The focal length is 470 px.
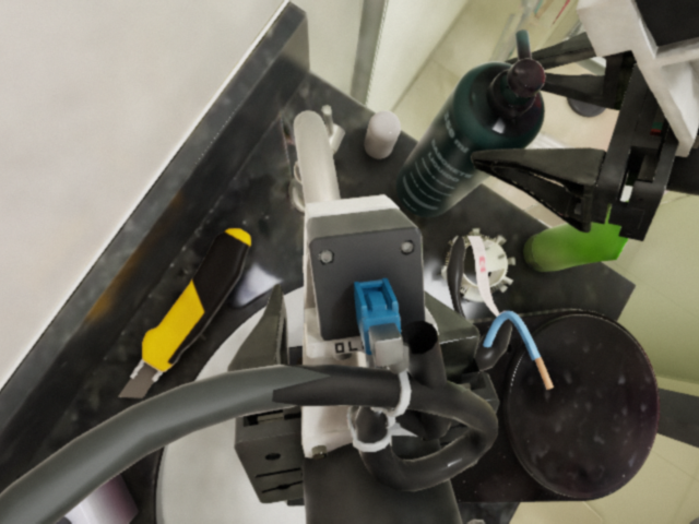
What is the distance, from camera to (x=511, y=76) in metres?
0.240

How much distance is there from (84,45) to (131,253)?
165 millimetres

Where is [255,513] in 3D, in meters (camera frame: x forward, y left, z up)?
(0.528, 0.104, -0.278)

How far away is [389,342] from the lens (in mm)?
104

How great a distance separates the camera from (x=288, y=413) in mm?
176

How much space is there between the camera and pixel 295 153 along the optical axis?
46.3 centimetres

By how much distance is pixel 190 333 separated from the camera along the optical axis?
0.418 m

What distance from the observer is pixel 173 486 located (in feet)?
1.540

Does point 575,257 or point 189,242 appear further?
point 189,242

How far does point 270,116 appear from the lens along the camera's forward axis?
0.449 m

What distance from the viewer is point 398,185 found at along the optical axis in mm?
413

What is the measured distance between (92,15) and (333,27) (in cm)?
35.6

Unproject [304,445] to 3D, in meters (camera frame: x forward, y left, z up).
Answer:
(0.167, 0.016, -0.065)

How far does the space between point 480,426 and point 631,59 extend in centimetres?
21.8

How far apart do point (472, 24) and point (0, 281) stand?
159.3 cm

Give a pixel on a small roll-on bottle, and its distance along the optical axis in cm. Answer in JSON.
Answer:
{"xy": [379, 126], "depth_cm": 41.3}

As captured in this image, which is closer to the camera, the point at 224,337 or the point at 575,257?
the point at 575,257

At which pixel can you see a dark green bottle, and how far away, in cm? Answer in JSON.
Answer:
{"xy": [468, 119], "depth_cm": 26.5}

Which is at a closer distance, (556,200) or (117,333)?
(556,200)

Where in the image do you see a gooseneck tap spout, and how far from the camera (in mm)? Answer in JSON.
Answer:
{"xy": [308, 132], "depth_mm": 240}
